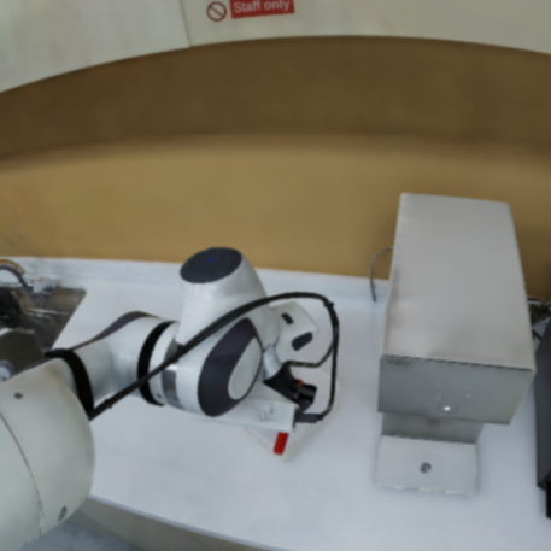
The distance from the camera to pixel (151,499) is 784mm.
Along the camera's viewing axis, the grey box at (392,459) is 746mm out.
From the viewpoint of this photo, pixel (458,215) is 648mm away.
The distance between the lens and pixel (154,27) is 462mm.
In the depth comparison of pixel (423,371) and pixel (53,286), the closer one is pixel (423,371).
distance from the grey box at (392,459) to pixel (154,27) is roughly 753mm
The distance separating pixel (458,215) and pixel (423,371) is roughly 279mm.
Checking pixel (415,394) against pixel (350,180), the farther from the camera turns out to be pixel (350,180).
